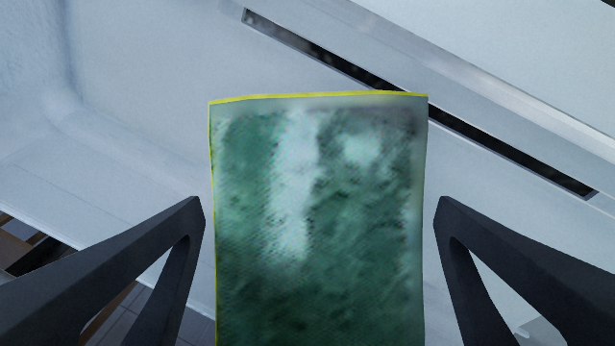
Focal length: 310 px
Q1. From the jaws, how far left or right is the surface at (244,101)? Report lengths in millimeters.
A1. left 26 mm

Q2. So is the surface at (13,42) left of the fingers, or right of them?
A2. left

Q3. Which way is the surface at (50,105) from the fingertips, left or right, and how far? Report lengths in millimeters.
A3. left 144 mm

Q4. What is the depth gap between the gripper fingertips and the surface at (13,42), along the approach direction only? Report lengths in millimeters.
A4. about 55 mm

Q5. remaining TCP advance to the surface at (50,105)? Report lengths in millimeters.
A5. about 65 mm

